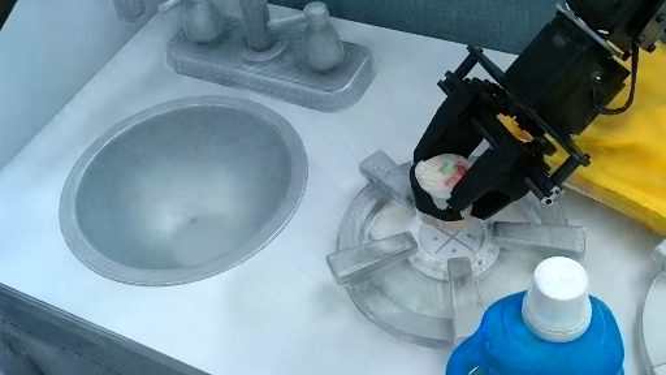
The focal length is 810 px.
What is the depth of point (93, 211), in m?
0.533
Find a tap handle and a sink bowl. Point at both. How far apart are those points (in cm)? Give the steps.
Tap handle: pixel (200, 25), depth: about 57.2 cm
Sink bowl: pixel (197, 206), depth: about 57.6 cm
Gap in the image plane: about 12.8 cm
Depth gap = 57.6 - 57.2 = 0.4 cm
Straight-line distance = sqrt(gap in the image plane^2 + depth gap^2) = sqrt(12.8^2 + 0.4^2) = 12.8 cm
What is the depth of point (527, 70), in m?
0.392
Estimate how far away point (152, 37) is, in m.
0.625
